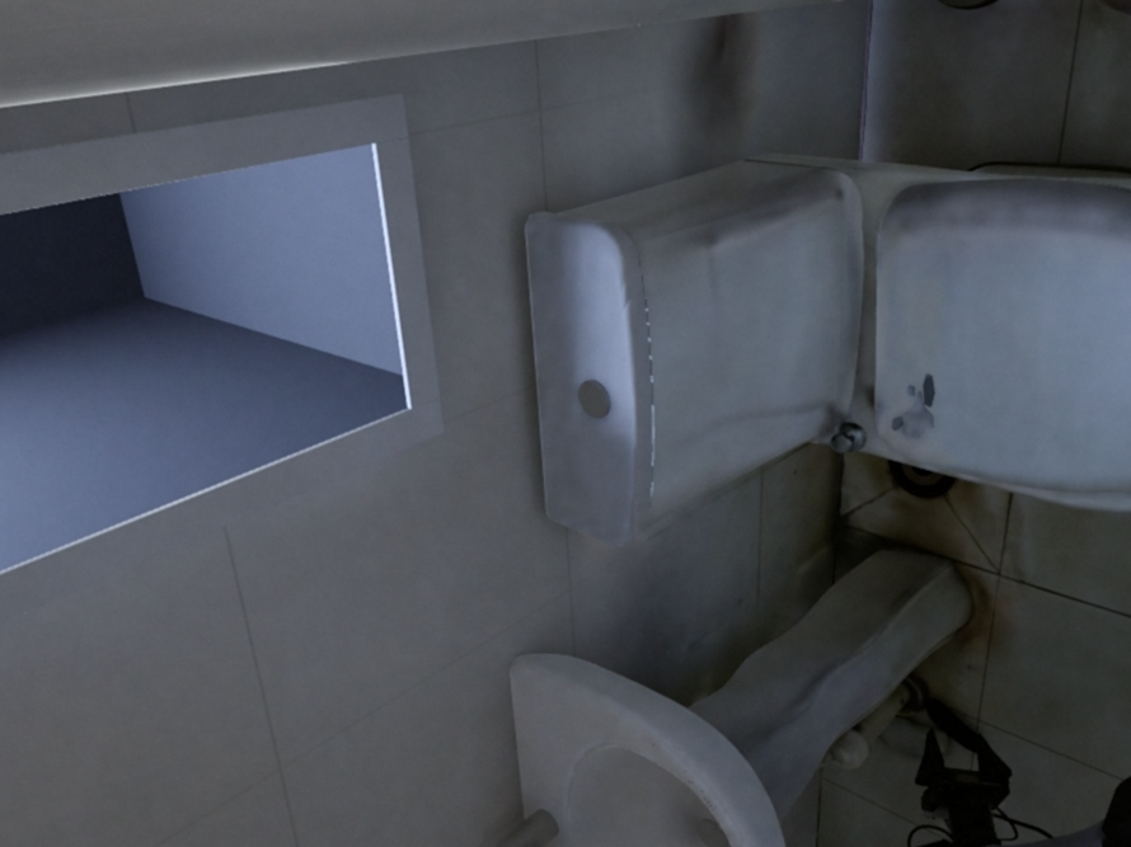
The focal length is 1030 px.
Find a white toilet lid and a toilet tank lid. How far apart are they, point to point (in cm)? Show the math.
White toilet lid: pixel (996, 325), depth ≈ 109.8 cm
Toilet tank lid: pixel (596, 365), depth ≈ 107.9 cm
Gap across the image ≈ 43.2 cm
Depth gap = 109.8 - 107.9 = 1.9 cm
Total distance = √(gap across the image² + depth gap²) = √(43.2² + 1.9²) = 43.2 cm
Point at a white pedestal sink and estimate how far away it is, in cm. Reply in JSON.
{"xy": [614, 796], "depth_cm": 135.3}
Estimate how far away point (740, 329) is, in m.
1.150
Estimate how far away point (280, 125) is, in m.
0.879
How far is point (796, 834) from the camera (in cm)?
213.0
